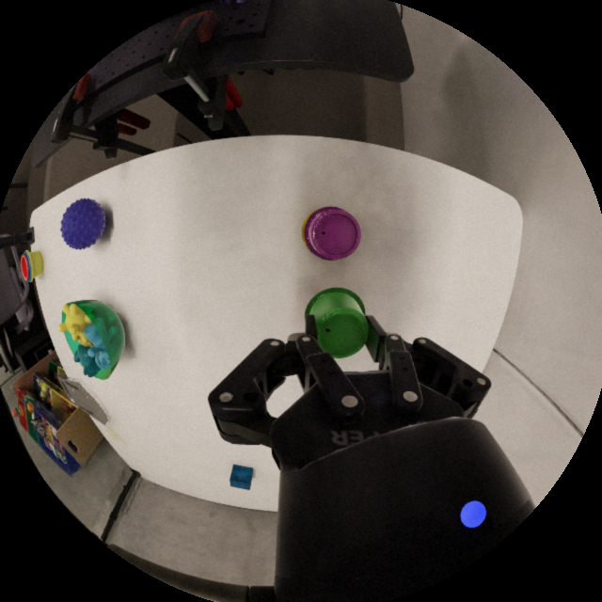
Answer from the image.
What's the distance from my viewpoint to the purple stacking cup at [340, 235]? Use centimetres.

About 19 centimetres.

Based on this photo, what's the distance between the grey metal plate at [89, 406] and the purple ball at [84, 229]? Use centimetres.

It comes to 62 centimetres.

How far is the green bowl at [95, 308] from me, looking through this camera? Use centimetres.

Approximately 24 centimetres.

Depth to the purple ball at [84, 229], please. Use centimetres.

About 19 centimetres.

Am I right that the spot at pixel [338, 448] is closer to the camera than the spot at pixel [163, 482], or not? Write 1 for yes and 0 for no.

1

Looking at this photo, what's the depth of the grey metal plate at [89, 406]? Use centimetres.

About 40 centimetres from the camera.

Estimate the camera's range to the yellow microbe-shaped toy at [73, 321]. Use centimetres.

That's 20 centimetres.

